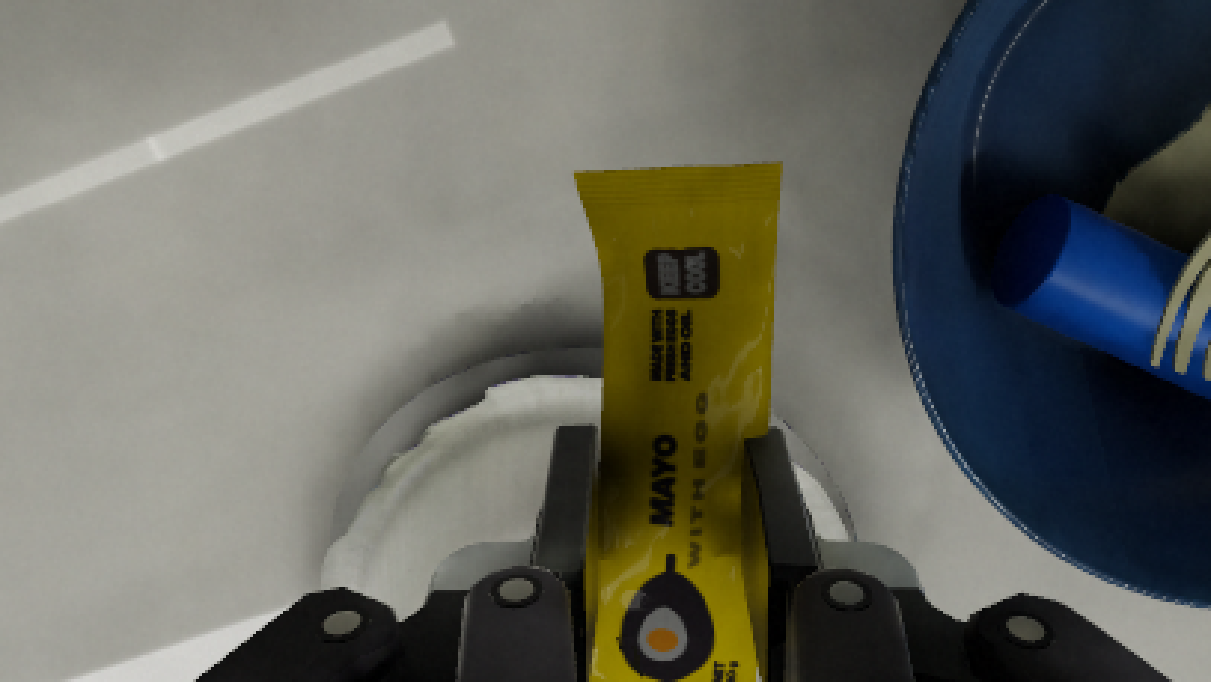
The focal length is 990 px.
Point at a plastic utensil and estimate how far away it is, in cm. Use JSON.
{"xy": [1170, 204], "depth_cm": 25.0}
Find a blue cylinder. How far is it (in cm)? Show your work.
Position in the image: (1075, 275)
Edges: (1112, 354), (1164, 244)
Span in pixels = √((1164 - 1112)² + (354 - 244)²) = 122 px
Real span ≈ 2.9 cm
Distance = focal length × real span / span in pixels = 990 × 2.9 / 122 = 23.5 cm
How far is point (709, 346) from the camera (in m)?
0.145
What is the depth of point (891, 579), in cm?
12.3
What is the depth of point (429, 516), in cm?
24.8
